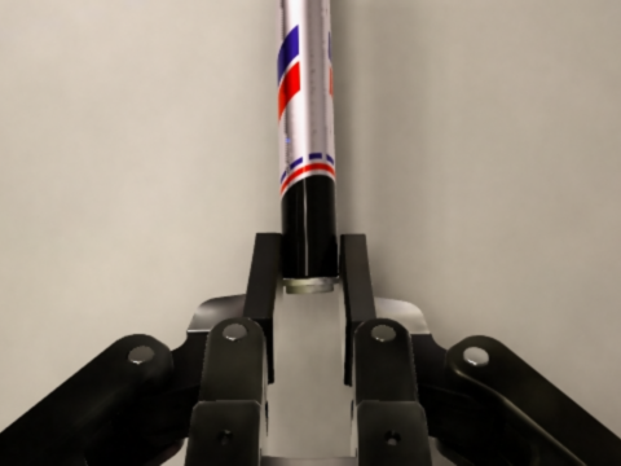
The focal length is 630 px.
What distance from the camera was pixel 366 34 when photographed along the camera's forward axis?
0.209 meters

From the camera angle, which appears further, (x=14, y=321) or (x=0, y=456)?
(x=14, y=321)

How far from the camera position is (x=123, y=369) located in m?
0.123

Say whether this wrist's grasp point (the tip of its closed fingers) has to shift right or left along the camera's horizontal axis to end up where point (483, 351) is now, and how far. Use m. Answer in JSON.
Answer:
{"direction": "right", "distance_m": 0.035}

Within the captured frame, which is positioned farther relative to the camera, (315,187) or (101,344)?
(101,344)

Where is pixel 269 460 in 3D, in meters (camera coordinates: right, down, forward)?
(-0.007, 0.040, 0.109)

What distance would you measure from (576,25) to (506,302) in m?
0.095

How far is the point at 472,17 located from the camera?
0.210 meters

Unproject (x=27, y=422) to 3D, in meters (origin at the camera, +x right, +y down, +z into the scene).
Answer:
(-0.050, 0.034, 0.112)

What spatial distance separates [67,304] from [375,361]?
0.120 m

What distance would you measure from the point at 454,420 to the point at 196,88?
0.135 meters

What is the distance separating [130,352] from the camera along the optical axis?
12.6 cm

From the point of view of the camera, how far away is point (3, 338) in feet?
0.663

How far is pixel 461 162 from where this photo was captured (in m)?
0.206

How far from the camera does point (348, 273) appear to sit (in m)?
0.154

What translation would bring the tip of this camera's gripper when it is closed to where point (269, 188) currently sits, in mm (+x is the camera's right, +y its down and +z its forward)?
(-13, -23, 30)

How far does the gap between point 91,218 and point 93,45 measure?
58 millimetres

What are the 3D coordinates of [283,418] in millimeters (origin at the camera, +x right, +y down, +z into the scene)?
(-8, 59, 200)

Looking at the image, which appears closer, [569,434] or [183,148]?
[569,434]

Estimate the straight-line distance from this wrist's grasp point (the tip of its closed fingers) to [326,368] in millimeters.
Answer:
44

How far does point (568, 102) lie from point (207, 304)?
138 millimetres

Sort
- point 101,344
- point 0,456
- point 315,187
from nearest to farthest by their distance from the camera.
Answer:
point 0,456 < point 315,187 < point 101,344

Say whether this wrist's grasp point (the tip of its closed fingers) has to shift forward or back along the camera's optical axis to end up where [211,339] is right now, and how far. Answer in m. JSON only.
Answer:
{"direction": "back", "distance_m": 0.046}

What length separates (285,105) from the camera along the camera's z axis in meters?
0.168

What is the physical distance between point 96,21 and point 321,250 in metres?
0.115

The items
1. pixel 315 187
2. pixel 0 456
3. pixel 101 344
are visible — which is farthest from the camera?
pixel 101 344

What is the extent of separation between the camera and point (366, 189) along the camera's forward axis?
8.08 inches
